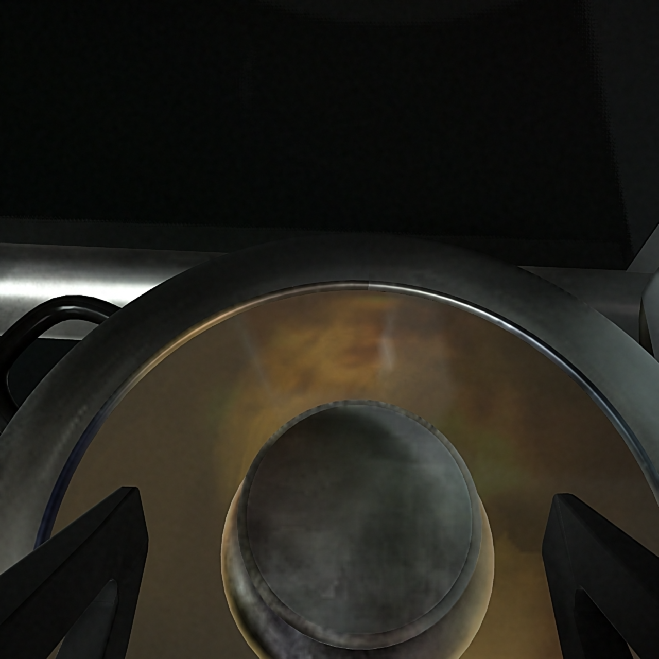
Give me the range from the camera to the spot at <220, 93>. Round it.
29 cm
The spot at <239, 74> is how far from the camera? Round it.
28 cm
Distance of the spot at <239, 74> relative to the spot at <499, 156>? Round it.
14 cm
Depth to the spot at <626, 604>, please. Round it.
8 cm
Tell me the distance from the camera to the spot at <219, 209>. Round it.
37 cm
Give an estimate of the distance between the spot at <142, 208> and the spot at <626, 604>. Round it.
35 cm
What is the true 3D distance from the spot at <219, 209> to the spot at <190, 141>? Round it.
6 cm
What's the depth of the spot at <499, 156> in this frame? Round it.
32 cm
